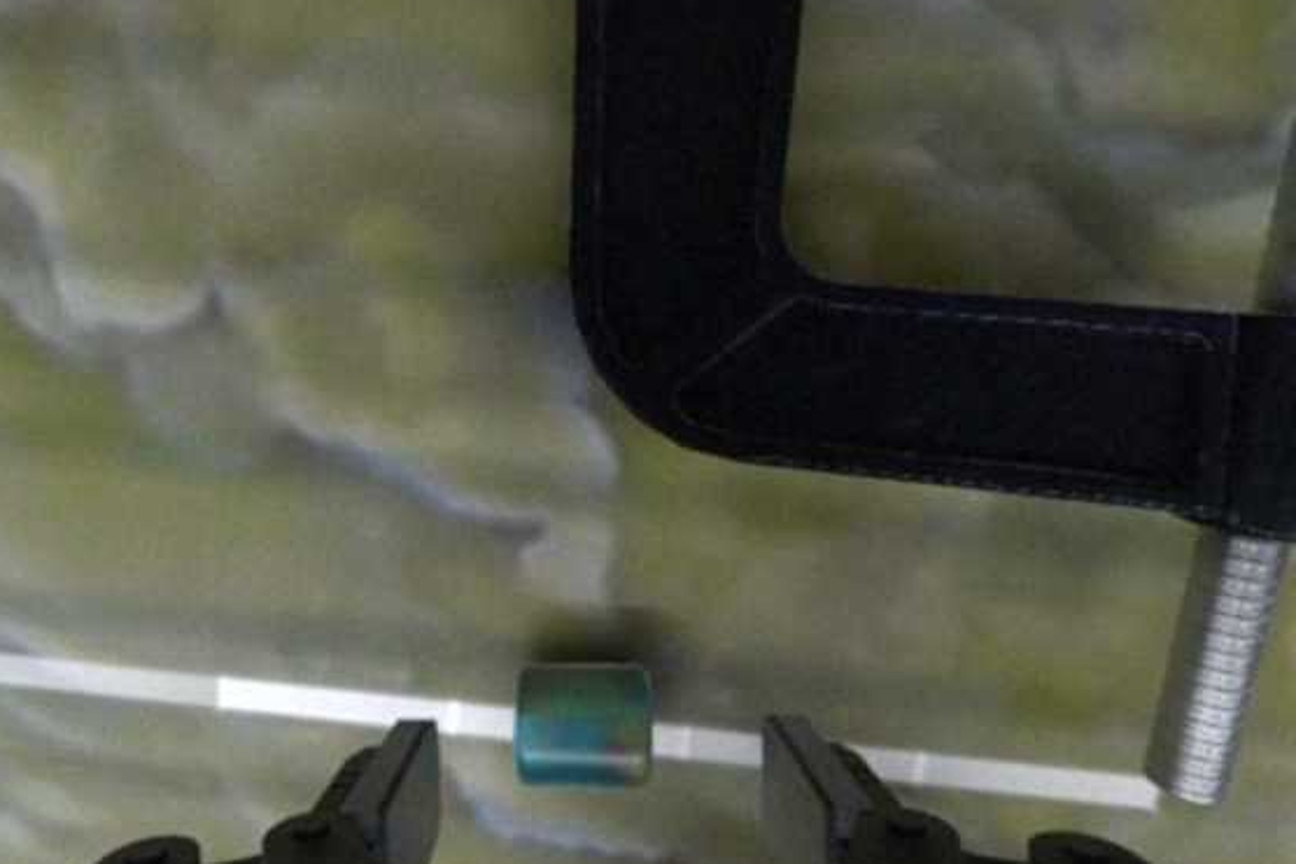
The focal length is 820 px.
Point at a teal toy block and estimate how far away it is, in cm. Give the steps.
Location: (574, 727)
Edges: (512, 726), (652, 726)
Span in the image = 652 - 512 = 140 px
Actual span ≈ 2.8 cm
Distance from the camera = focal length * actual span / span in the image = 820 * 2.8 / 140 = 16.4 cm
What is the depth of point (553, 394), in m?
0.17
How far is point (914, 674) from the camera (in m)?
0.18
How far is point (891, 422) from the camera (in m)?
0.14
